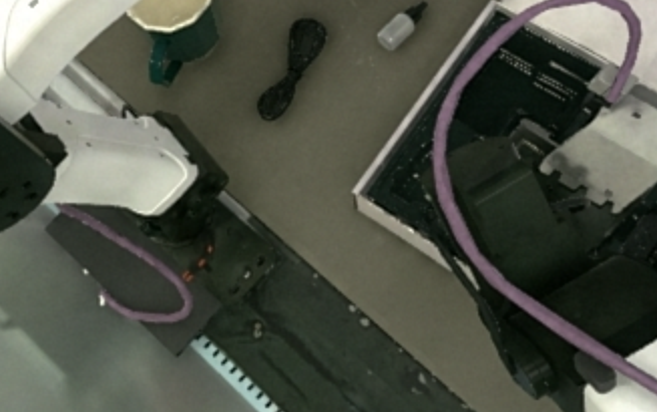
Tell me how far into the scene the black coiled cable at pixel <314, 27> sits, measured from the camera.
=> 84.7 centimeters
Distance, the black coiled cable at pixel <314, 27> to the spot at pixel <416, 127>?
=> 15.6 centimeters
Work out how far the spot at pixel <416, 127> is from the camera's viewpoint.
=> 77.4 centimeters
Range to the spot at pixel <501, 286>?
=> 45.6 centimeters
How far away does the spot at pixel <451, 75> sit from the point where this was shot?
=> 80.9 centimeters
